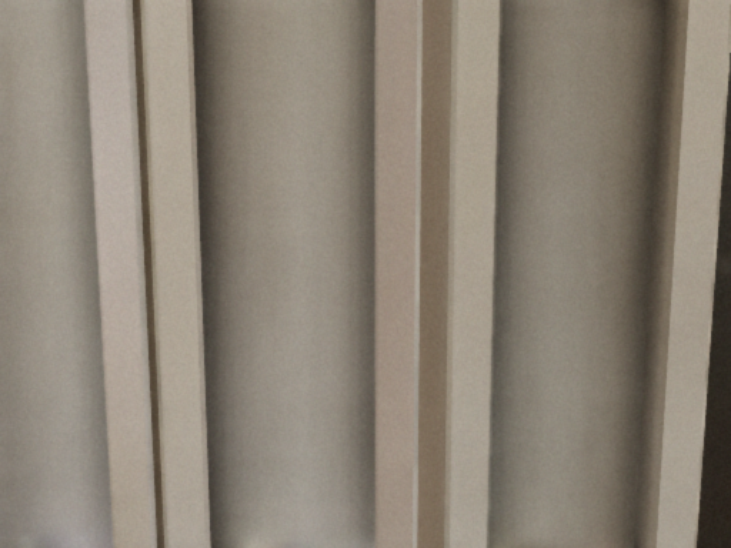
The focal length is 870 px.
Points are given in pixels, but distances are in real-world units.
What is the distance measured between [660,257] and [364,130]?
1.10 inches

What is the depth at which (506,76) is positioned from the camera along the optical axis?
0.249 feet

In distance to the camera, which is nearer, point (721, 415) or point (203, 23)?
point (203, 23)

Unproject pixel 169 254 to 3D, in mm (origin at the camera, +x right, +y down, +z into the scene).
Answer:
(-15, -1, 66)

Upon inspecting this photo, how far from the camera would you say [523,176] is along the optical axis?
0.08 m

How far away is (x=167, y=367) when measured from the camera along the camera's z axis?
6.8cm

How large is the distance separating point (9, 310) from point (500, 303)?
1.75 inches

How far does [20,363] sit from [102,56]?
32 millimetres

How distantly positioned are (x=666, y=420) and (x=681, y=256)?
13mm

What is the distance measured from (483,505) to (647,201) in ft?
0.10

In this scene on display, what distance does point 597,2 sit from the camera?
75 mm

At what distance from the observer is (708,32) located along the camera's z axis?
6.4 cm

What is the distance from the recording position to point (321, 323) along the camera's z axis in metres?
0.08

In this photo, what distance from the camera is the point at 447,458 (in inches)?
2.74

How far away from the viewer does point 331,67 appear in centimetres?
7.6

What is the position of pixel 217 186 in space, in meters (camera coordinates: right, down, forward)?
(-0.013, -0.008, 0.077)

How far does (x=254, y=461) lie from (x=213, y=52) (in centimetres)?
3.7

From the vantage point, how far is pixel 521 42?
0.07 metres

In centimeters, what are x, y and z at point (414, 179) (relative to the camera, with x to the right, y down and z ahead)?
(0.4, -0.7, 6.5)

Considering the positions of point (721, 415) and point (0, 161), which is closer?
point (0, 161)
